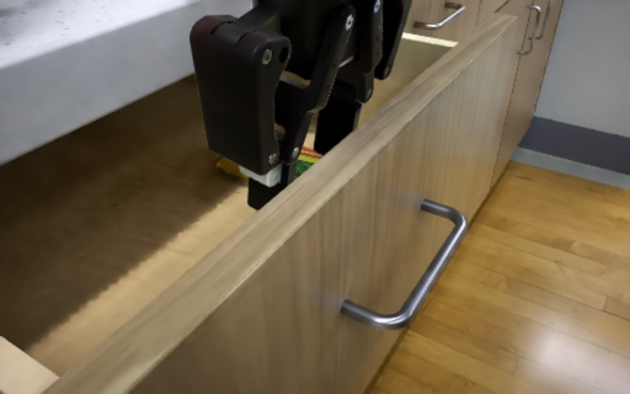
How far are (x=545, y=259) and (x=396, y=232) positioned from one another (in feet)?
4.03

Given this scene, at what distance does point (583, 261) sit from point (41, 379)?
1.45 m

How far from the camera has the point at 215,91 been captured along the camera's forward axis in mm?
187

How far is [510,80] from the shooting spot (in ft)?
4.08

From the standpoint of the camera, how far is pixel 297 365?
23.2cm

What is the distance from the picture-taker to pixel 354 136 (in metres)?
0.25

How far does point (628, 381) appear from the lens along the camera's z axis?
3.552 ft

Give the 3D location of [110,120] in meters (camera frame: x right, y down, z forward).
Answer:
(-0.191, -0.072, 0.495)

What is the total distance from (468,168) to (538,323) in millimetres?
937

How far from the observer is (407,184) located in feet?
0.95

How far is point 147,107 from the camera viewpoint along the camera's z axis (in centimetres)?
51.6

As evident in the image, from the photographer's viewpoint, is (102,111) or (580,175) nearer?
(102,111)

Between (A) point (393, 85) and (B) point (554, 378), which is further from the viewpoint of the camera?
(B) point (554, 378)

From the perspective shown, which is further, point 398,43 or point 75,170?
point 75,170

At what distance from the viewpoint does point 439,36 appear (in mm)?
716

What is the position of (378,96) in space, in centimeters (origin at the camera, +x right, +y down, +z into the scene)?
(5.4, -8.5, 45.0)

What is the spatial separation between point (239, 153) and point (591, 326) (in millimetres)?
1230
